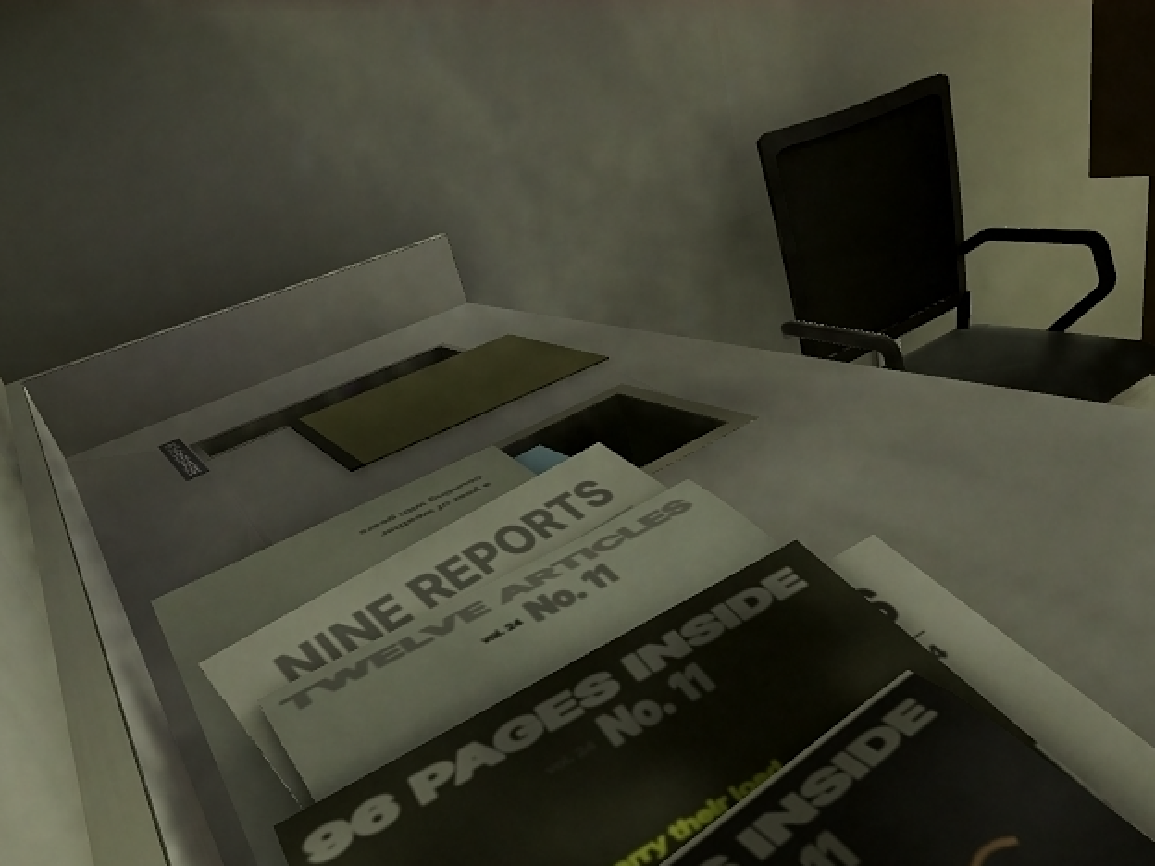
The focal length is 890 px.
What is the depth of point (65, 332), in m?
1.09
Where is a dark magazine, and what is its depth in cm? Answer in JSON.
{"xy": [435, 842], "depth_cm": 25.9}
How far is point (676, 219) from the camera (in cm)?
152.8
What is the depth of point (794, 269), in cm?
151.3
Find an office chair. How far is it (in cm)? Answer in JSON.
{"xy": [828, 171], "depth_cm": 153.2}
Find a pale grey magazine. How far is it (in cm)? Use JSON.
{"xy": [395, 585], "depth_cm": 36.9}
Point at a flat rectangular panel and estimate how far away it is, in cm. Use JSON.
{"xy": [467, 382], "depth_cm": 96.5}
